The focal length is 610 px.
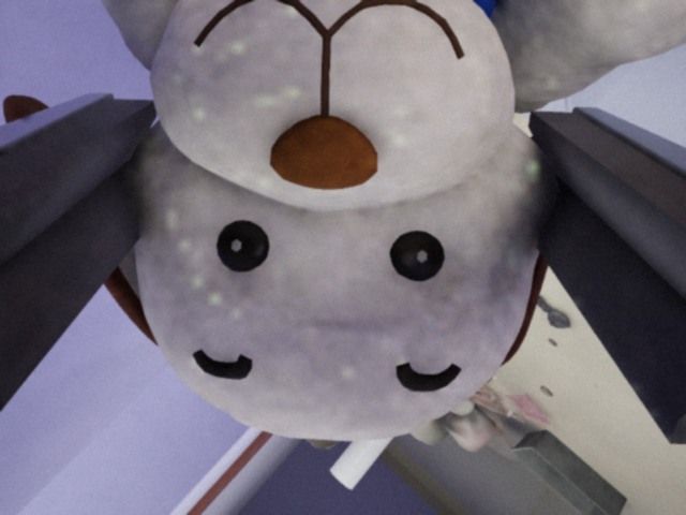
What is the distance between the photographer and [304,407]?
93mm

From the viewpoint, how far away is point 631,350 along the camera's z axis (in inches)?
2.64

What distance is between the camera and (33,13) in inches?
12.65

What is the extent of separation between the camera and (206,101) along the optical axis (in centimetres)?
6.3

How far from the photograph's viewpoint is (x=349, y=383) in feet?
0.29

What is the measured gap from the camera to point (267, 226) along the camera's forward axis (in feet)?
0.29

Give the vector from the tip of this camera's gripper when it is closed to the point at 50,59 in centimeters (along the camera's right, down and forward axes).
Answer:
(-16.6, -9.2, 23.4)

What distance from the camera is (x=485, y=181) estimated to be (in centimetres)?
8.8

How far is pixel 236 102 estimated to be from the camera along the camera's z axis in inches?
2.44

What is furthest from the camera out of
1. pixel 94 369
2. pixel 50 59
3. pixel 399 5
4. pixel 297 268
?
pixel 94 369

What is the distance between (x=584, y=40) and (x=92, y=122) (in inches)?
2.70

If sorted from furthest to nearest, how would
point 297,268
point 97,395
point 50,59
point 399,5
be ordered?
point 97,395, point 50,59, point 297,268, point 399,5

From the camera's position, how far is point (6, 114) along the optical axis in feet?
0.36

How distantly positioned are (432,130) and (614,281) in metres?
0.03

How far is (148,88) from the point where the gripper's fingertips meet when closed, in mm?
361

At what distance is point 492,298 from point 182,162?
0.164ft

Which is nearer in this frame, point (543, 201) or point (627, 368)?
point (627, 368)

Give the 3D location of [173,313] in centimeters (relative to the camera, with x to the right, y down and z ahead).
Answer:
(-2.6, 0.9, 9.5)

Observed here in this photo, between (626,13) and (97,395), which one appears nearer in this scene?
(626,13)

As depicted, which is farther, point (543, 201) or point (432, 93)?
point (543, 201)

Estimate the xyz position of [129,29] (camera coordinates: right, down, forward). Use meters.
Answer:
(-0.032, -0.034, 0.093)

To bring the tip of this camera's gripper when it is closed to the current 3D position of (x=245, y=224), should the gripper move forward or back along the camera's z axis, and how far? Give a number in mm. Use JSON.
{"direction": "back", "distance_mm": 29}

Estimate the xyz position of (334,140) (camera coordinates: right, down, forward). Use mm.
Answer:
(-1, -11, 60)

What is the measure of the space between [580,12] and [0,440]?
702 millimetres

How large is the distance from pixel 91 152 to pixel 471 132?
48 mm

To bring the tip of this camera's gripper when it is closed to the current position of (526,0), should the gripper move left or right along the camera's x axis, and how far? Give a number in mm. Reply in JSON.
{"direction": "right", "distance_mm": 25}
